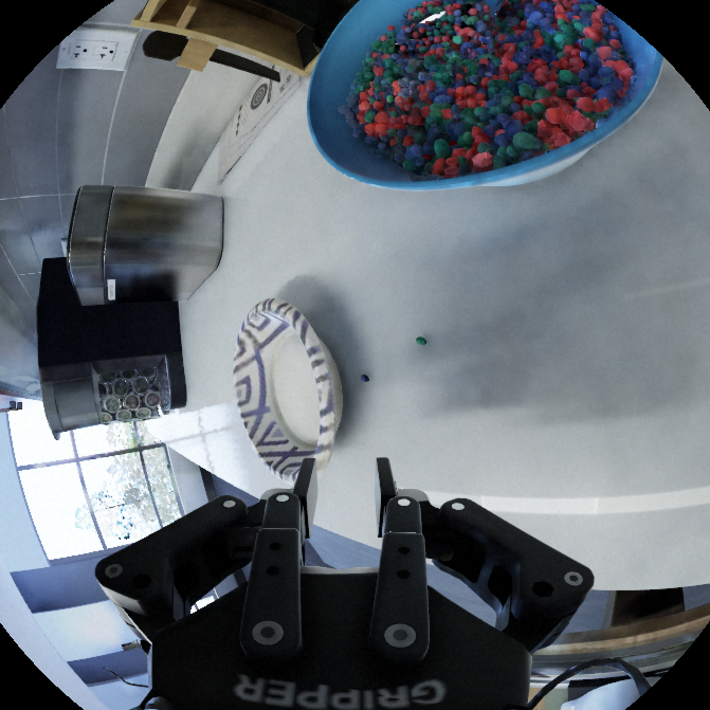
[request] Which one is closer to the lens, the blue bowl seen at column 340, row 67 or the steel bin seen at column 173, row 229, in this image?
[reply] blue bowl
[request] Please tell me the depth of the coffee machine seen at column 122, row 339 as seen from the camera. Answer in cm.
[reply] 47.4
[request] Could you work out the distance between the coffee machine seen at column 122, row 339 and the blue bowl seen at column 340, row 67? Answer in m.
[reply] 0.589
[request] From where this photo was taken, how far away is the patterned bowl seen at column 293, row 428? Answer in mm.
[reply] 273
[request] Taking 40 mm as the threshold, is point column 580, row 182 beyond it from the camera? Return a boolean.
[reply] true
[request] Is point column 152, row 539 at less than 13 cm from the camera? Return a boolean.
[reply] true
